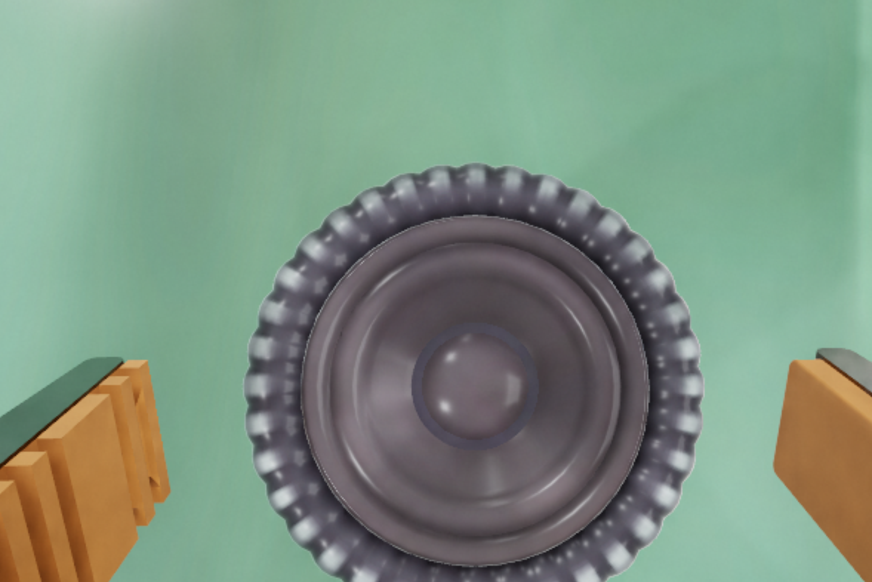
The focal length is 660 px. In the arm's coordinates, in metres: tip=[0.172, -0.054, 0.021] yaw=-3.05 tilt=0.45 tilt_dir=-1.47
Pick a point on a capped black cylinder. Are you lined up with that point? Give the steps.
Capped black cylinder: pixel (473, 422)
Spot straight below the gripper: (473, 413)
Error right in the picture ≈ 0.000 m
Error up in the picture ≈ -0.001 m
Picture right, in the arm's axes = (cos(yaw), sin(yaw)) = (cos(-3.05), sin(-3.05)) = (-0.996, -0.091)
Picture up, in the arm's axes = (-sin(yaw), cos(yaw)) = (0.091, -0.996)
Move = error right × picture right + error up × picture up = 0.000 × (-0.996, -0.091) + (-0.001) × (0.091, -0.996) = (0.000, 0.001) m
Target = tip + move = (0.172, -0.054) + (0.000, 0.001) = (0.172, -0.053) m
Distance to move = √(0.000² + 0.001²) = 0.001 m
Lined up (within 0.02 m)? 0.001 < 0.02, so yes
